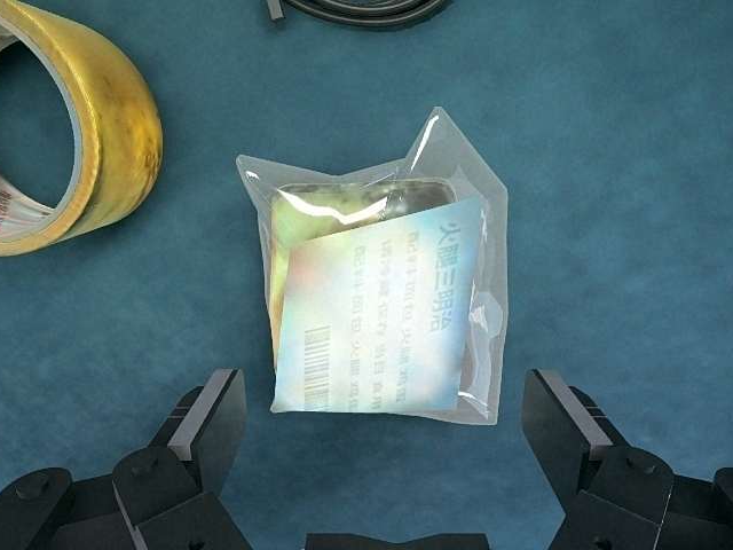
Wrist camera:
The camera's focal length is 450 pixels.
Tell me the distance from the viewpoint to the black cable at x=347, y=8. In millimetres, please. Looks like 184 millimeters.
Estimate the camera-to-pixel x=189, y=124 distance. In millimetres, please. About 205 millimeters from the camera.
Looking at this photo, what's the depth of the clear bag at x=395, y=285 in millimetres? That's 177 millimeters.
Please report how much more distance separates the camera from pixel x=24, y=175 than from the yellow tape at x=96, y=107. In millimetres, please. About 55 millimeters further away.
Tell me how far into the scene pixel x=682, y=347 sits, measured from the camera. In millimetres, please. It's 235 millimeters away.
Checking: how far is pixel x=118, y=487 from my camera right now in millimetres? It's 87 millimeters away.
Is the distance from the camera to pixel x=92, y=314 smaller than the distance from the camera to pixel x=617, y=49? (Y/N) N.
